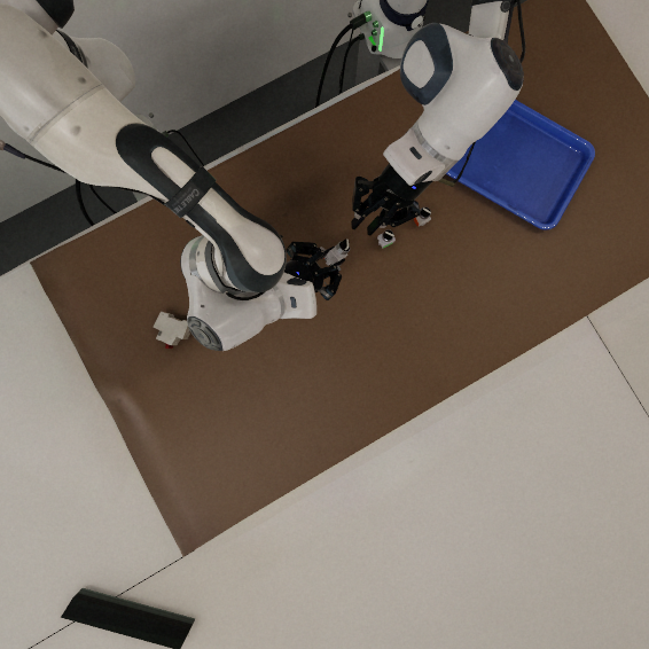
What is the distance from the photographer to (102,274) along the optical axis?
98.2 centimetres

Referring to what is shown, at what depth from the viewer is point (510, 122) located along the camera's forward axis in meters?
0.986

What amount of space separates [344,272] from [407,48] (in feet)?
1.684

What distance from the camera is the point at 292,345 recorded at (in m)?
0.972

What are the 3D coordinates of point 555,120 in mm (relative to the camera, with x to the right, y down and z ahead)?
(607, -535, 988)

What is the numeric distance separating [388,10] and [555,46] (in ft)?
1.501

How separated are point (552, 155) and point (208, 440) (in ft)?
3.704

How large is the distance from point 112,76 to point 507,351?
3.387 feet

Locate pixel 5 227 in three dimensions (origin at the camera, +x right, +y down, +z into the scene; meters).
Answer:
(-1.406, -0.429, 1.754)

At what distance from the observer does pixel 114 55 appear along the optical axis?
2.376 ft

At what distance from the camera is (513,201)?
977 millimetres

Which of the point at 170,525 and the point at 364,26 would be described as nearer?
the point at 170,525

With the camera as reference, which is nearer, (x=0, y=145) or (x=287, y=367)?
(x=0, y=145)

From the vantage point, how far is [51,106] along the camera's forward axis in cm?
41.8

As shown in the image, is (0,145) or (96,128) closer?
(96,128)

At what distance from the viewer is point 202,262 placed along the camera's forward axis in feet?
1.848

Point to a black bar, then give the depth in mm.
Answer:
(170,631), 915 mm

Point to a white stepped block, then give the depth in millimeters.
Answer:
[167,331], 937 millimeters

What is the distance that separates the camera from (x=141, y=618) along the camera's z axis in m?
0.916
